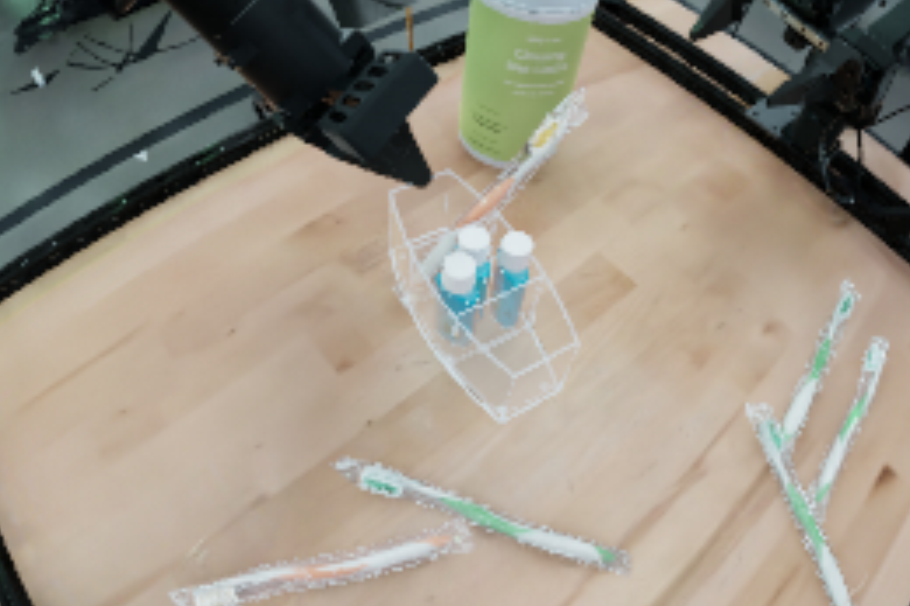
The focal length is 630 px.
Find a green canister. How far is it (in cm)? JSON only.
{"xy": [540, 5], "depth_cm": 46.4}
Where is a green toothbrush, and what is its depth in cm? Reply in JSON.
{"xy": [796, 411], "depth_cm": 48.4}
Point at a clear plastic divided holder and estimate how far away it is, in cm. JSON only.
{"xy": [512, 327], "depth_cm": 47.8}
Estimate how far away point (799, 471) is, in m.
0.463
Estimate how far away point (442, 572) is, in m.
0.380
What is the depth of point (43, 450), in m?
0.363
